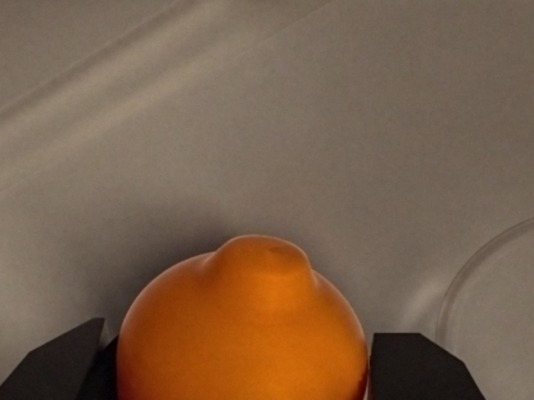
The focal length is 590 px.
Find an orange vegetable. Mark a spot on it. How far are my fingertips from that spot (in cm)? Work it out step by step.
Where the fingertips would meet: pixel (248, 373), depth ≈ 8.6 cm
Orange vegetable: pixel (291, 393), depth ≈ 6.3 cm
Ahead = object depth − fingertip depth = 6.3 − 8.6 = -2.3 cm
Right of the fingertips ≈ 0.7 cm
Down from the fingertips ≈ -0.3 cm
Total distance = √(ahead² + right² + down²) = √((-2.3)² + 0.7² + (-0.3)²) = 2.4 cm
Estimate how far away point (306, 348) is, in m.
0.065
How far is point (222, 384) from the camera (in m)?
0.062
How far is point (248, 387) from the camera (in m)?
0.062
